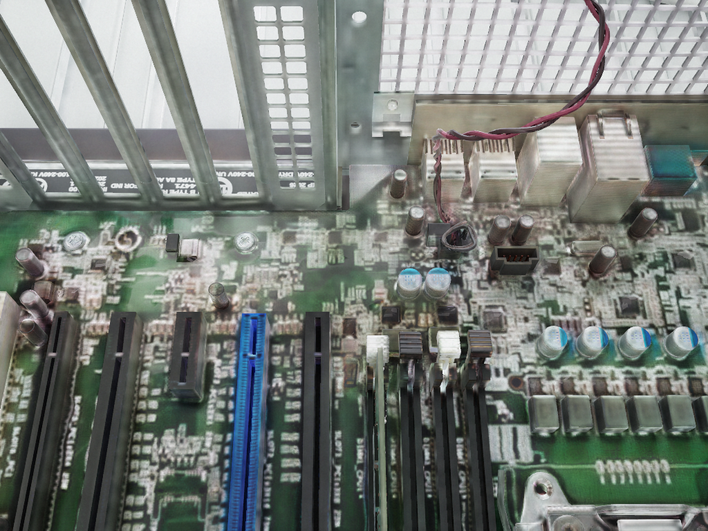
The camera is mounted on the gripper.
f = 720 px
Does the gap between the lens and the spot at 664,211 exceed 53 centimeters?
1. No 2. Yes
1.
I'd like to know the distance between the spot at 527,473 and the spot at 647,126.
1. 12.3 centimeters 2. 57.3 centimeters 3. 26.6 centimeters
1.
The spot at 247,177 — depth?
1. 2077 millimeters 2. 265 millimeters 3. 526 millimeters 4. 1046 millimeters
2.
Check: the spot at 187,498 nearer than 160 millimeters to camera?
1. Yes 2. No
2.
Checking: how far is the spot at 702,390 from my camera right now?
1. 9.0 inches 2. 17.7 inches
1.
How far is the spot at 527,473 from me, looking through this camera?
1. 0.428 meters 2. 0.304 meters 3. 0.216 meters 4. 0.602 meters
3.
